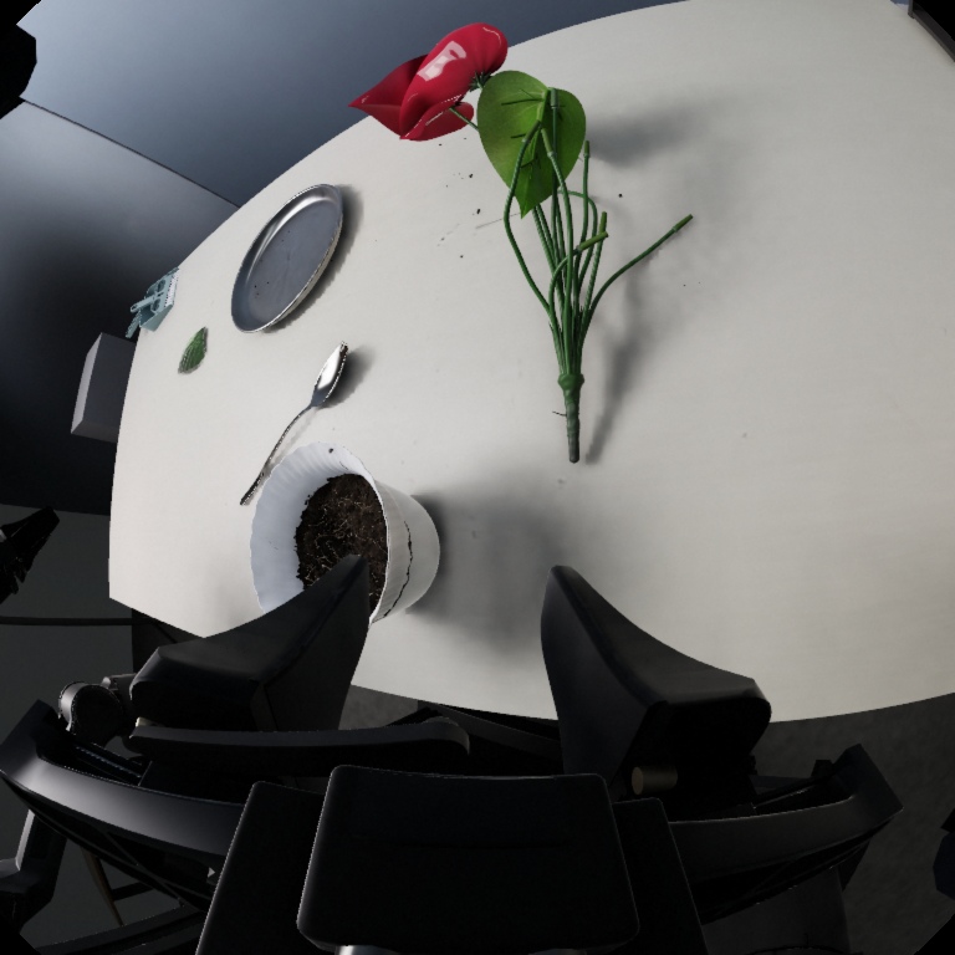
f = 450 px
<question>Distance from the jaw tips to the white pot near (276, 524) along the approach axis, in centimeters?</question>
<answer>14.5 centimeters along the approach axis.</answer>
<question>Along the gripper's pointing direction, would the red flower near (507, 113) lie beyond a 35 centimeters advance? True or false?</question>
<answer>False.</answer>
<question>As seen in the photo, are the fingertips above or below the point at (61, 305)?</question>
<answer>In the photo, the fingertips are below the point at (61, 305).</answer>
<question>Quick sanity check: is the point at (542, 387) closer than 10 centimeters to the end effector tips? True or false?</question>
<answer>False.</answer>
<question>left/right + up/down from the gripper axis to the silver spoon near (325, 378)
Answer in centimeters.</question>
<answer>The gripper should go 12.6 centimeters left and 2.6 centimeters up.</answer>
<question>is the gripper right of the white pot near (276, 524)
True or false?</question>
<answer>True.</answer>
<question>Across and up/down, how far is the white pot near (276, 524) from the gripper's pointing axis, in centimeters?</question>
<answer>It's 12.5 centimeters left and 5.1 centimeters down.</answer>
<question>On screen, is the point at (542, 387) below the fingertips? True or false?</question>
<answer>False.</answer>
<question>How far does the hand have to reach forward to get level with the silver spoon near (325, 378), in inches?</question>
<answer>11.0 inches along the approach axis.</answer>
